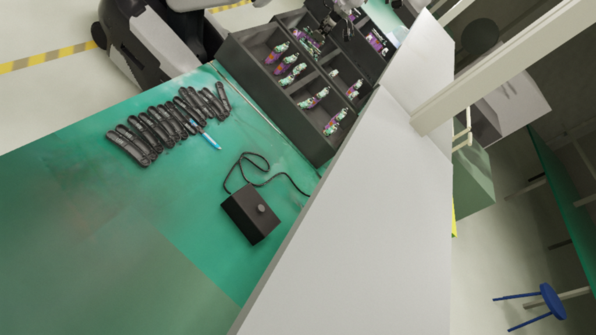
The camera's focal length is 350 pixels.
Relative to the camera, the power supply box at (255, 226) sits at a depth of ninety-one centimetres.
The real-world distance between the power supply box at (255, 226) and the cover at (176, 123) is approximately thirty-seven centimetres.
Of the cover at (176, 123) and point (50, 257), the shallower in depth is point (50, 257).
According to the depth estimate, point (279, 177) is one hundred sixteen centimetres from the camera.
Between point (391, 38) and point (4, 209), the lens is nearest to point (4, 209).
